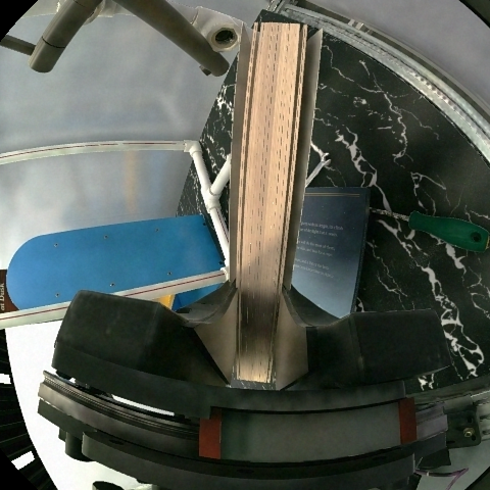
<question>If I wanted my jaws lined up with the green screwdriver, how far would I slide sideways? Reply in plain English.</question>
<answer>In the left-right direction, the green screwdriver is displaced from the claw by 16.5cm right.</answer>
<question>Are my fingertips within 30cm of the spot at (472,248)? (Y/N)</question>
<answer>Y.</answer>
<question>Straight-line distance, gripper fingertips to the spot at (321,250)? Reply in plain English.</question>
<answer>The distance separating the spot at (321,250) from the fingertips is 15.0cm.</answer>
